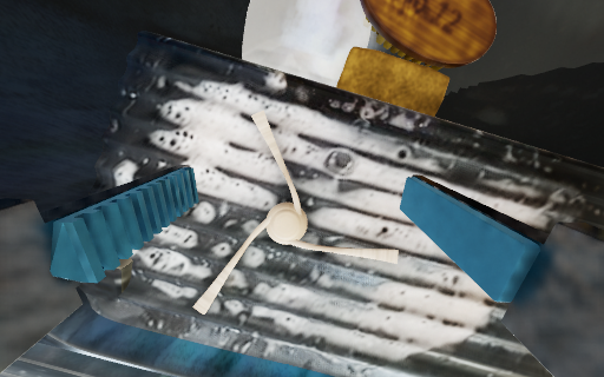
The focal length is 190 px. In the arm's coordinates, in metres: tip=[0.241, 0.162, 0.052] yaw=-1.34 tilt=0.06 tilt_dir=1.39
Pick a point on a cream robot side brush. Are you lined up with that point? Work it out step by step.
Cream robot side brush: at (295, 223)
Spot straight below the gripper: (306, 162)
Gap right in the image: about -0.004 m
Gap up in the image: about -0.036 m
Image right, in the arm's axes = (cos(yaw), sin(yaw)) = (cos(-1.34), sin(-1.34)) = (0.229, -0.973)
Image up, in the arm's axes = (-sin(yaw), cos(yaw)) = (0.973, 0.229)
Move = gap right * image right + gap up * image up = -0.004 * (0.229, -0.973) + (-0.036) * (0.973, 0.229) = (-0.036, -0.004) m
New position = tip + move = (0.241, 0.162) + (-0.036, -0.004) = (0.205, 0.158) m
Distance to move = sqrt((-0.036)^2 + (-0.004)^2) = 0.036 m
Lined up (within 0.02 m)? 0.036 >= 0.02, so no
